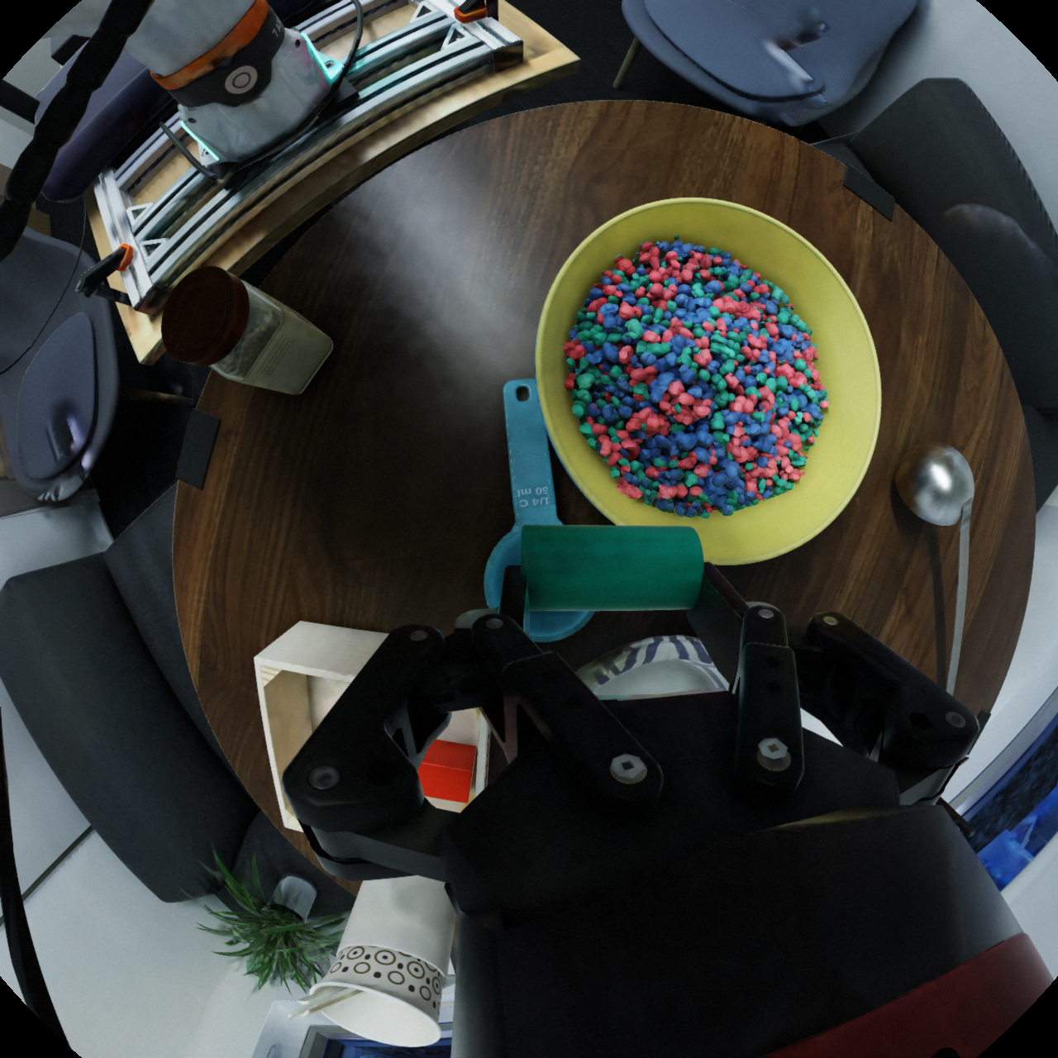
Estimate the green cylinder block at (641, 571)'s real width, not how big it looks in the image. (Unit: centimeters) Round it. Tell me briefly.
Just about 3 cm.
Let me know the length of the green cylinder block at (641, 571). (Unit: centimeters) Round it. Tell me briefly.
Roughly 6 cm.
